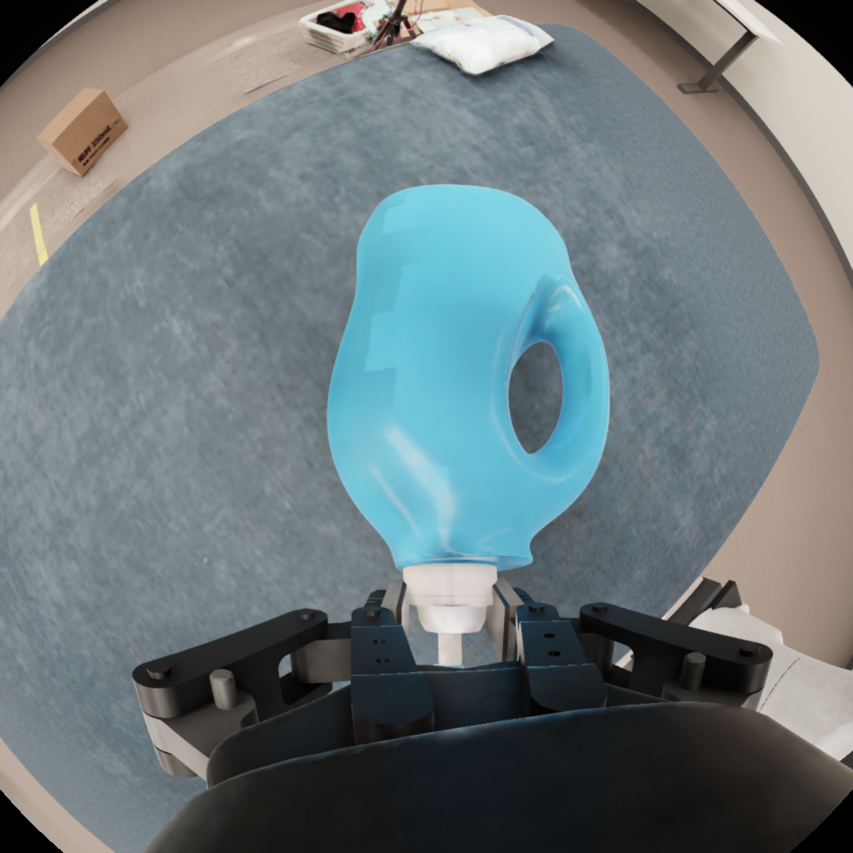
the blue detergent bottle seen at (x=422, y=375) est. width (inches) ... 4.5
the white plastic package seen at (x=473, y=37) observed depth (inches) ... 11.7
